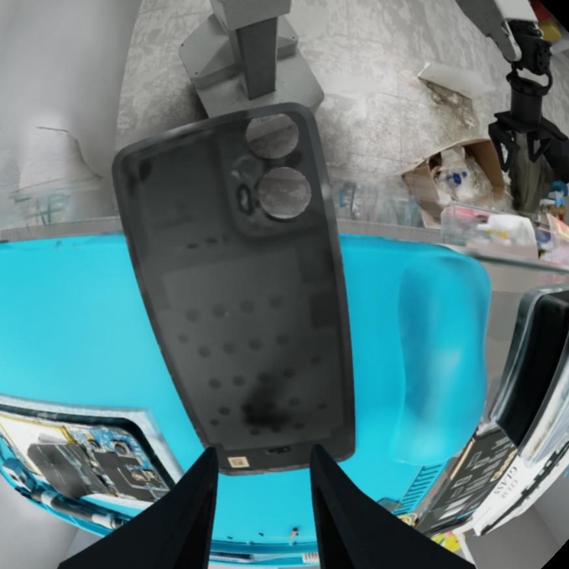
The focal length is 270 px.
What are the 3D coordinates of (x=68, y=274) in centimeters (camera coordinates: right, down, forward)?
(-9.4, -0.5, 9.3)

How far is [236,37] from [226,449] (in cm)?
86.1

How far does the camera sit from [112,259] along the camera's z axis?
0.093 meters

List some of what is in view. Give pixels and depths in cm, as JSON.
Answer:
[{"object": "black glass protector box", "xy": [467, 479], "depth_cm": 14.1}, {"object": "cardboard box", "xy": [482, 151], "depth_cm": 108.3}, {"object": "black phone back panel", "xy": [285, 367], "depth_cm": 10.5}, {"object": "plastic organizer box", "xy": [541, 367], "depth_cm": 9.4}]

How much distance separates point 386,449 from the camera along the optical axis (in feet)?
0.419

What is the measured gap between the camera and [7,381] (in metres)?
0.107

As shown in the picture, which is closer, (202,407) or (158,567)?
(158,567)

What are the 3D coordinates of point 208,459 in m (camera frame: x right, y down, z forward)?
(-0.026, 0.062, 0.079)

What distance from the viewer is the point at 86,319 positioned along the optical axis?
0.098 meters

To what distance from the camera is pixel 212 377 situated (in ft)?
0.345

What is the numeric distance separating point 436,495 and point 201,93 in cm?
135.7

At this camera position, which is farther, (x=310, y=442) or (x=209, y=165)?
(x=310, y=442)

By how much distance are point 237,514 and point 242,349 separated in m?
0.144

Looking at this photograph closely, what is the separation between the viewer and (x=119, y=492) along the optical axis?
11.9 centimetres

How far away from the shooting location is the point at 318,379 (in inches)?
4.25

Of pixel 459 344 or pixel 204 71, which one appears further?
pixel 204 71

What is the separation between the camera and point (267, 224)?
0.091 m

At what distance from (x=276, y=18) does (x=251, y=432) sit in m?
0.833
